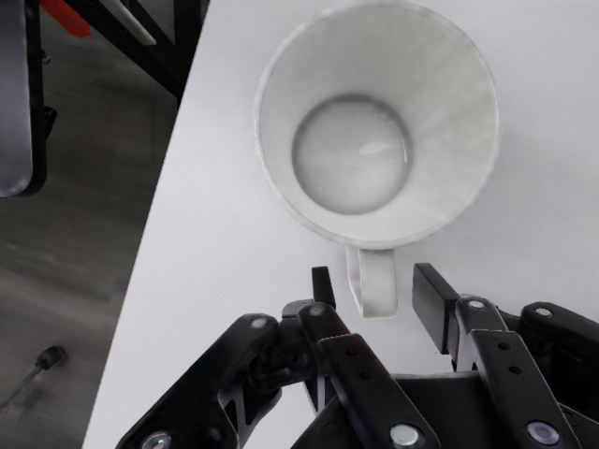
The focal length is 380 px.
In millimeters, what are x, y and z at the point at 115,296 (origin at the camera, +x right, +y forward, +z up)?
(-532, 1107, -210)

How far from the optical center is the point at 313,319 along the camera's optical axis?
0.387ft

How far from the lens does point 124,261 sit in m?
1.103

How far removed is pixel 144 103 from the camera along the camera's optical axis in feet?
3.570

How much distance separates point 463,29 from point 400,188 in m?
0.106

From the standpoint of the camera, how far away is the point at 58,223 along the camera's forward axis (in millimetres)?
1102

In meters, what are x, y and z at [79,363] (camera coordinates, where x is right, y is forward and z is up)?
(-0.642, 1.114, -0.405)

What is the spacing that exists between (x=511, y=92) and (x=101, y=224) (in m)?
1.117

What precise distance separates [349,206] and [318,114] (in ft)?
0.185

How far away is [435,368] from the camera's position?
23.8 centimetres

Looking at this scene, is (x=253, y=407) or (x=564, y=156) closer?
(x=253, y=407)

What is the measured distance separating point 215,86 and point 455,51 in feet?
0.463

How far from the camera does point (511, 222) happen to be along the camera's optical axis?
0.234 metres

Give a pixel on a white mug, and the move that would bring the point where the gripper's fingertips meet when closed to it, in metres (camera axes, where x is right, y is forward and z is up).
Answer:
[414,114], offset (0.030, 0.032, 0.085)

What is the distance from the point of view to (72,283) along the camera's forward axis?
1.107 metres

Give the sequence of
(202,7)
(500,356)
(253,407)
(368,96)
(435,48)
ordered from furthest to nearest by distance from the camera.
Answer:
(202,7), (368,96), (435,48), (253,407), (500,356)

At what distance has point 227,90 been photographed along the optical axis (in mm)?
234
